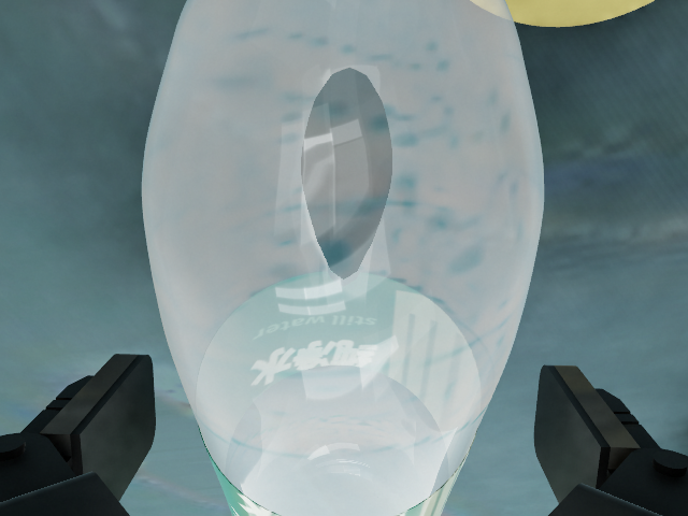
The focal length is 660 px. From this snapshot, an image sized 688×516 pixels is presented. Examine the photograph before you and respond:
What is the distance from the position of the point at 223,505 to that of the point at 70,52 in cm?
23.9

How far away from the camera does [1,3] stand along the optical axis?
0.110m

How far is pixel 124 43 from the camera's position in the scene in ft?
0.376

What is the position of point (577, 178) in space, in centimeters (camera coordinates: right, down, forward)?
(4.9, -1.7, 13.6)

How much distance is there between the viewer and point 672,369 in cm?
19.7

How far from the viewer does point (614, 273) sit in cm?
16.1

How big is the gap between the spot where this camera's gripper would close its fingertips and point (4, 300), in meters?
0.095

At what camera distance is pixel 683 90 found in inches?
4.65

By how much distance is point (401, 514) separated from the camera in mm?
126

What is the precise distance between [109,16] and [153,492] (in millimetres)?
235

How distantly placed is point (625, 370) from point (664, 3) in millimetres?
125

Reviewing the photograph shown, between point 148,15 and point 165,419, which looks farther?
point 165,419

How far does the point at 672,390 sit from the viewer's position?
20.8 centimetres

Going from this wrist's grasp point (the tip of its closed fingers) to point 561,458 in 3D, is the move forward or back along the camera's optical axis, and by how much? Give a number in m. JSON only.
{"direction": "back", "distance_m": 0.025}

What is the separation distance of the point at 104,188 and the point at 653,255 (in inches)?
4.99

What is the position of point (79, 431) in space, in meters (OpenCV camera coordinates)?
(-0.043, 0.028, 0.109)

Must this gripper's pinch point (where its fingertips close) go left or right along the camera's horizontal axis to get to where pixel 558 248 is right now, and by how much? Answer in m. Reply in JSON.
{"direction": "right", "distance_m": 0.050}

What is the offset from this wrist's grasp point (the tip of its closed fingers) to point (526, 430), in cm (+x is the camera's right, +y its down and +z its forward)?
(6.5, 3.2, 8.2)

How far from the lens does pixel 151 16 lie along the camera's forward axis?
110 millimetres

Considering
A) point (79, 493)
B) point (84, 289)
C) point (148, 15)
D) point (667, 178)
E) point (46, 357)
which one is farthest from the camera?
point (46, 357)

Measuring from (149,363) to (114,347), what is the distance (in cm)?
5.7

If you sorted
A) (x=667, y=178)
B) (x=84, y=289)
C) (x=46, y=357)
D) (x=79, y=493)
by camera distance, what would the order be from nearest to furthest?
(x=79, y=493) → (x=667, y=178) → (x=84, y=289) → (x=46, y=357)

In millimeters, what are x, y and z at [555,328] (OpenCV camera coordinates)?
(59, 20, 181)

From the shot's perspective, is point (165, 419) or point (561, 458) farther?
point (165, 419)

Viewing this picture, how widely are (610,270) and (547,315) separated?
23 millimetres

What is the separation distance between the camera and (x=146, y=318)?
18.2 cm

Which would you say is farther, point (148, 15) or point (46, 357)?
point (46, 357)
